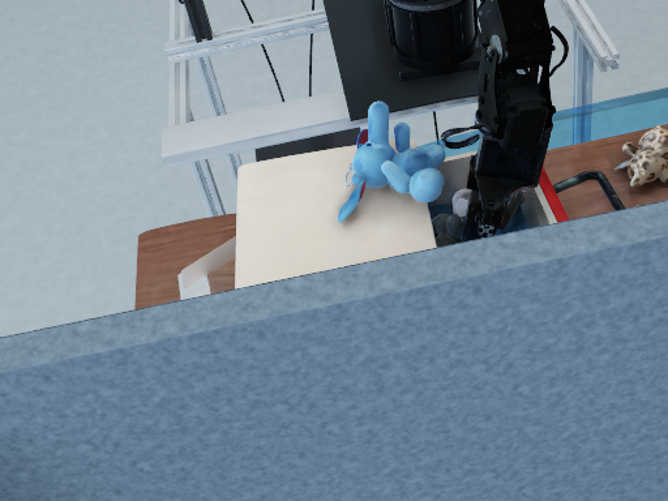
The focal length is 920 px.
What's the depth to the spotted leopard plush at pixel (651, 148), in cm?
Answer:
roughly 81.6 cm
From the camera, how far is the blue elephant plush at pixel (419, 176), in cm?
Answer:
roughly 67.3 cm
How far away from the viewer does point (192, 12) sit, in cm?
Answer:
roughly 108.7 cm
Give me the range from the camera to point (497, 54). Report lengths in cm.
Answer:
roughly 60.8 cm
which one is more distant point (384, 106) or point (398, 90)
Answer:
point (398, 90)
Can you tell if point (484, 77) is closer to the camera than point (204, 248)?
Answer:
yes
